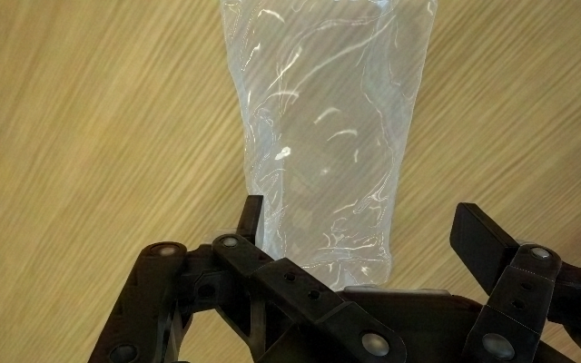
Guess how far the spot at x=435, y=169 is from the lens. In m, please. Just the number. 0.223
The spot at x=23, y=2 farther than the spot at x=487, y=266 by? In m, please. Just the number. 0.052
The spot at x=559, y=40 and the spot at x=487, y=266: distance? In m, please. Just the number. 0.145
